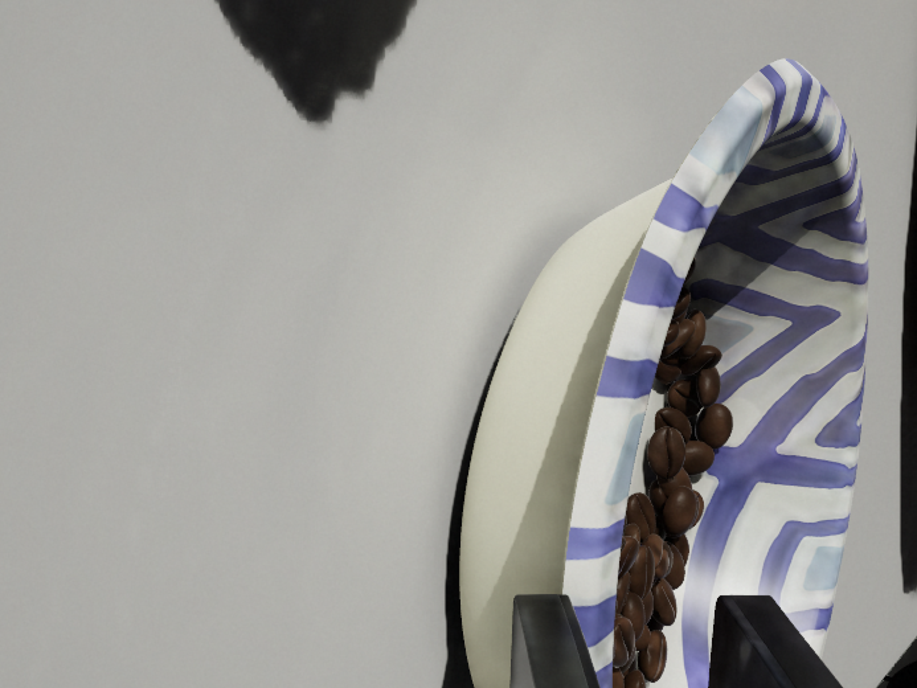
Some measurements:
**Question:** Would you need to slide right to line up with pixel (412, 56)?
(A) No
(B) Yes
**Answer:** (A)

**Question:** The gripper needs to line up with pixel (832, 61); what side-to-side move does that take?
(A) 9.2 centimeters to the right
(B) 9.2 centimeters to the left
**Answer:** (A)

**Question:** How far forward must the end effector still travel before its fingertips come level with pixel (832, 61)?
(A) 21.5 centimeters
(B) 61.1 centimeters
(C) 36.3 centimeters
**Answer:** (A)

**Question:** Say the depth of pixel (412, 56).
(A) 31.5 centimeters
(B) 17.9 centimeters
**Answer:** (B)

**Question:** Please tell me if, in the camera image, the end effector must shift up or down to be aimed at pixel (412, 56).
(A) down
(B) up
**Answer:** (B)

